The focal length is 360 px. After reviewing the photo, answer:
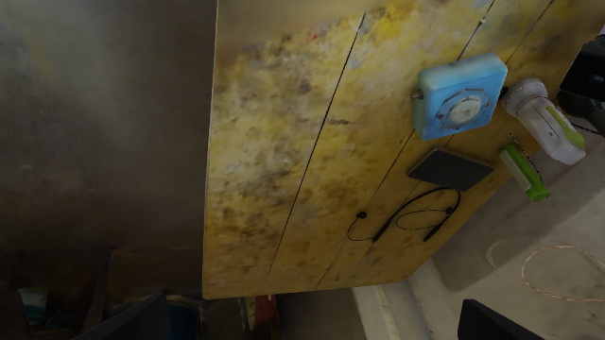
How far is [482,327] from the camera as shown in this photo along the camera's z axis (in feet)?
0.312

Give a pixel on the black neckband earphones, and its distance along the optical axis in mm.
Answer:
(379, 232), 783 mm

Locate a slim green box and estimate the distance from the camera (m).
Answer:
(516,162), 0.607 m

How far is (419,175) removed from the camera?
2.089ft

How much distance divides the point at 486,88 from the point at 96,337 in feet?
1.634

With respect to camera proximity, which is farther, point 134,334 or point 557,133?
point 557,133

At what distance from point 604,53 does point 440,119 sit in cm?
19.1

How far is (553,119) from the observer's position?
1.523 feet

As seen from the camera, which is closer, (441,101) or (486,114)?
(441,101)

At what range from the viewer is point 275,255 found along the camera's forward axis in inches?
31.05

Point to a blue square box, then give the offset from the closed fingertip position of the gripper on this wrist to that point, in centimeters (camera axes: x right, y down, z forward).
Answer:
[446, 93], offset (17.9, -14.1, 34.7)

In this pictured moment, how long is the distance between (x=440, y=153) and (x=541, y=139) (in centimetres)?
15.3

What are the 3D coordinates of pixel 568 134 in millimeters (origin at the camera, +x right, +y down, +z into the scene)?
(331, -44, 450)

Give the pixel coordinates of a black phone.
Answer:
(443, 163)

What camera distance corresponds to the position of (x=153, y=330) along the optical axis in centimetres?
10.1

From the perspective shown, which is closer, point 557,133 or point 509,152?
point 557,133

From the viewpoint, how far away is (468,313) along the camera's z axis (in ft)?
0.341

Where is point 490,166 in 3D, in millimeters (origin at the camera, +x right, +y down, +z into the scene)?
(342, -6, 660)

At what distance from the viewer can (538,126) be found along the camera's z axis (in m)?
0.477

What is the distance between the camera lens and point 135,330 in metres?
0.091

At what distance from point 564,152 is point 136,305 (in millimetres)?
522
